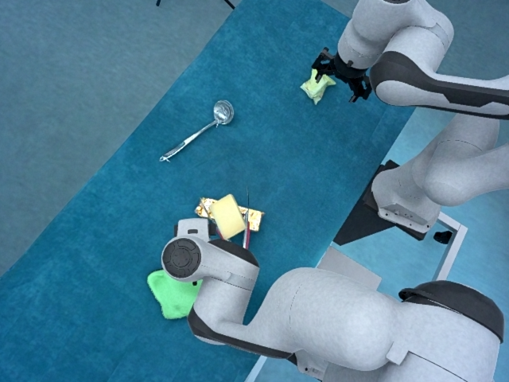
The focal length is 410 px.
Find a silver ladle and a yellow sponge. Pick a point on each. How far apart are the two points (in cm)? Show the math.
Silver ladle: at (226, 114), depth ≈ 124.6 cm
Yellow sponge: at (229, 224), depth ≈ 109.1 cm
Gap in the image plane ≈ 32.5 cm
Depth gap = 124.6 − 109.1 = 15.5 cm
Straight-line distance = √(gap in the image plane² + depth gap²) = √(32.5² + 15.5²) = 36.0 cm
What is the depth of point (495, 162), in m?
0.820
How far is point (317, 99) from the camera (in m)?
1.306
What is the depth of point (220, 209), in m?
1.099
